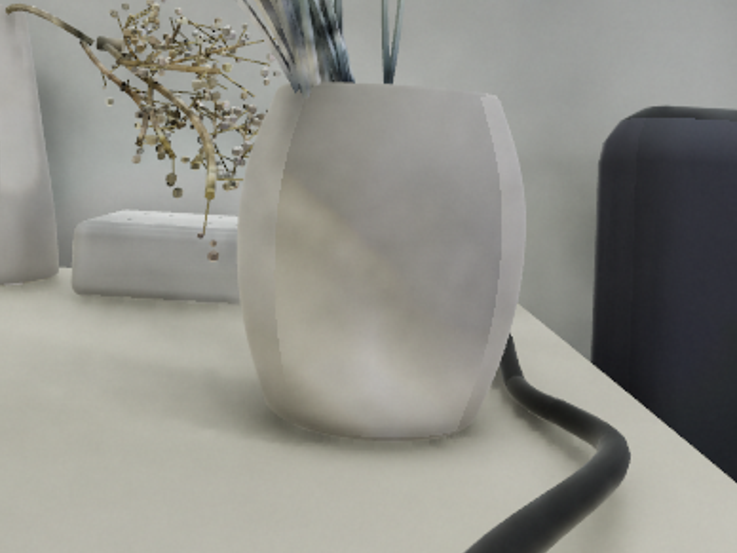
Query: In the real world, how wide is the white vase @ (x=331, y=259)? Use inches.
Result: 2.6
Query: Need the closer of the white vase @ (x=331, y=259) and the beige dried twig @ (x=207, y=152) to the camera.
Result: white vase
